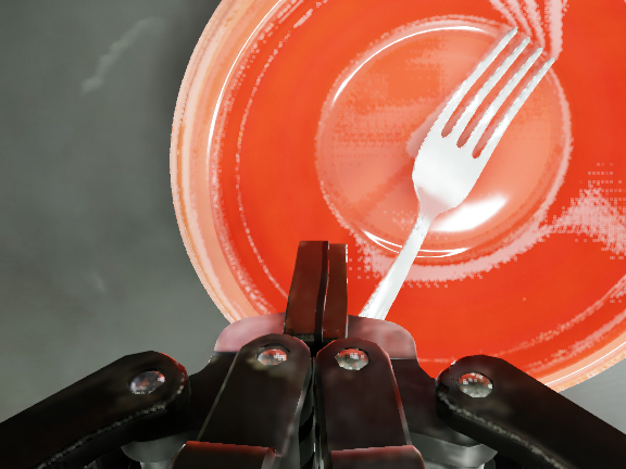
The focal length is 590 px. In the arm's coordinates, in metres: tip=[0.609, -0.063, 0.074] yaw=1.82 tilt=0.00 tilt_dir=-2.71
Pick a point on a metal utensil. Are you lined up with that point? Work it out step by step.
Metal utensil: pixel (437, 189)
Going straight down, the gripper lands at: (335, 145)
Error right in the picture ≈ 0.037 m
Error up in the picture ≈ -0.010 m
Picture right, in the arm's axes = (cos(yaw), sin(yaw)) = (cos(1.82), sin(1.82)) = (-0.247, 0.969)
Picture up, in the arm's axes = (-sin(yaw), cos(yaw)) = (-0.969, -0.247)
Move = error right * picture right + error up * picture up = 0.037 * (-0.247, 0.969) + (-0.010) * (-0.969, -0.247) = (0.001, 0.038) m
Goal = tip + move = (0.609, -0.063) + (0.001, 0.038) = (0.610, -0.025) m
Length of the move = sqrt(0.001^2 + 0.038^2) = 0.038 m
Lined up (within 0.02 m)? 0.038 >= 0.02, so no
